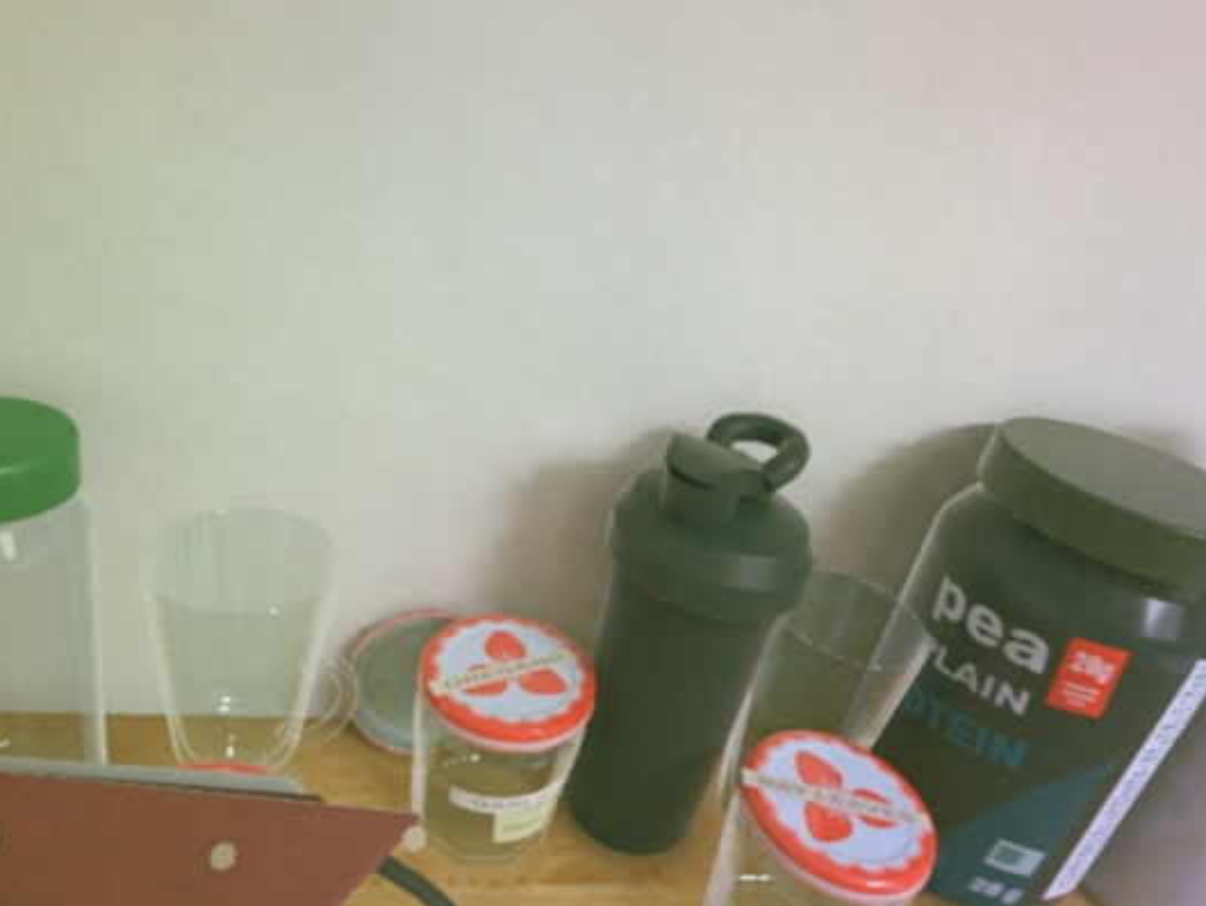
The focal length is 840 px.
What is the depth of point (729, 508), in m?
0.345
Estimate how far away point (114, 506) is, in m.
0.384
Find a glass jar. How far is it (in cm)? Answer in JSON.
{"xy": [483, 788], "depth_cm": 36.6}
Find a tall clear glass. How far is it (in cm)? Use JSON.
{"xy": [237, 590], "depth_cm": 38.3}
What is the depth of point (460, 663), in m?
0.384
